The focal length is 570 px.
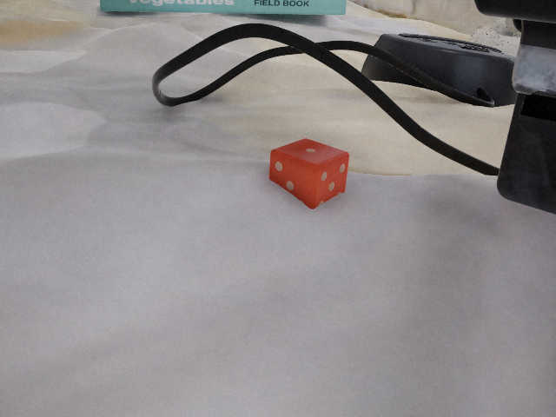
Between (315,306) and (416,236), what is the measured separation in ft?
0.138

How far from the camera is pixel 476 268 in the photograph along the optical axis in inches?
5.37

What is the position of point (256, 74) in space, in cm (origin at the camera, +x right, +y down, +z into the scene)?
(-1.3, -8.1, 34.4)

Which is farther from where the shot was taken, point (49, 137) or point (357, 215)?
point (49, 137)

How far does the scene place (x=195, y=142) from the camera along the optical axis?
228 millimetres

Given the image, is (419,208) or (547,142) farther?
(419,208)

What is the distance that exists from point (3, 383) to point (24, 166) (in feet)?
0.259

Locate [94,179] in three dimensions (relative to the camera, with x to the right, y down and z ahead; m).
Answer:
(-0.049, -0.008, 0.151)

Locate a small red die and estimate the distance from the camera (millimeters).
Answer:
(324,176), 148 millimeters

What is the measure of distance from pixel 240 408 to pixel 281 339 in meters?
0.022

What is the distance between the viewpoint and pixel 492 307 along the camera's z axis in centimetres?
12.2

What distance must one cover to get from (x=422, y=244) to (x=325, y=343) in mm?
51

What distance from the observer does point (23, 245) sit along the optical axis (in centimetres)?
12.8

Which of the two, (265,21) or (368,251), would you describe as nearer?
(368,251)

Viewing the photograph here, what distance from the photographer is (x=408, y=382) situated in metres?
0.096

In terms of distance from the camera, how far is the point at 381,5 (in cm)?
94.3

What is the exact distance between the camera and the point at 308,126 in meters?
0.262

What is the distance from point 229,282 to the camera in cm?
12.6
